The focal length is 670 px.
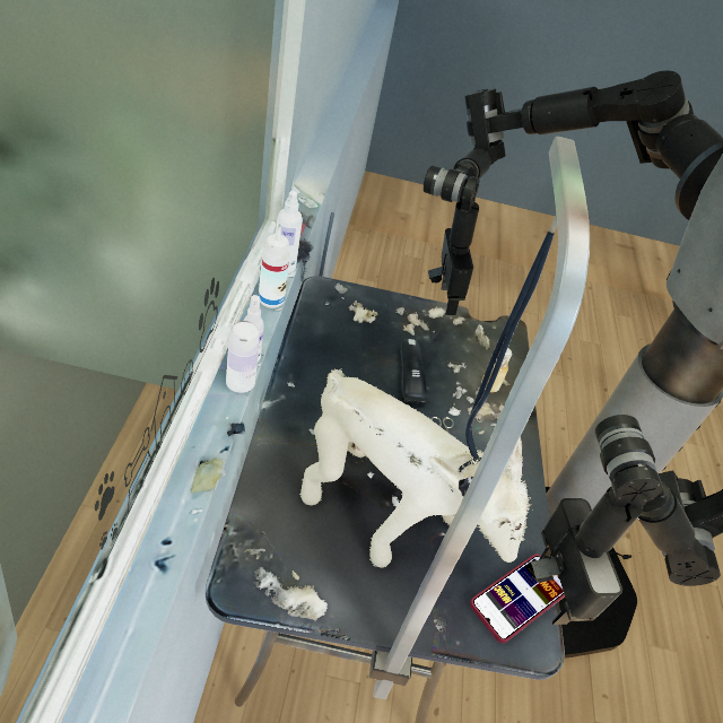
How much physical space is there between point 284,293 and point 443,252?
40.4 cm

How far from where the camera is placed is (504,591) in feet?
3.656

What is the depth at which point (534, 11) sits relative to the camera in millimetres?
2772

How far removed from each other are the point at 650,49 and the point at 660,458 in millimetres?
2119

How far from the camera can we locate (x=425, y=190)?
4.439ft

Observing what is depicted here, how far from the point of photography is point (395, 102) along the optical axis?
10.224ft

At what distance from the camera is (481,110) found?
1.535 m

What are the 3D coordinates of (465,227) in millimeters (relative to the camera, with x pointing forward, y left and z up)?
(1376, -214, 274)

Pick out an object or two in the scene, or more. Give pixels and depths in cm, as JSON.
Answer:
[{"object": "white dropper bottle", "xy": [272, 280], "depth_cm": 126.9}, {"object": "dark leash", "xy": [499, 346], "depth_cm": 80.3}, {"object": "white dog", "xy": [345, 424], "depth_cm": 108.4}]

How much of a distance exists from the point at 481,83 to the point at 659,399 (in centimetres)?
212.8

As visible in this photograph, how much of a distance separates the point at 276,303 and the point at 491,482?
0.715m

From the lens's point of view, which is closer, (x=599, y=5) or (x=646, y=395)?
(x=646, y=395)

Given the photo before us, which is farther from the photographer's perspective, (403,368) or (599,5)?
(599,5)

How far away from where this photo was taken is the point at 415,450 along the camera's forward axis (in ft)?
3.330

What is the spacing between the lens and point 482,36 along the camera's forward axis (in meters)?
2.867

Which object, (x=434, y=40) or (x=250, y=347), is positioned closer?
(x=250, y=347)

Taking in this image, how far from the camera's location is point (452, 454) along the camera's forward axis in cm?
100.3

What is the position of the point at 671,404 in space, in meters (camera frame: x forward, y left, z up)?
(1.317, -0.607, -0.085)
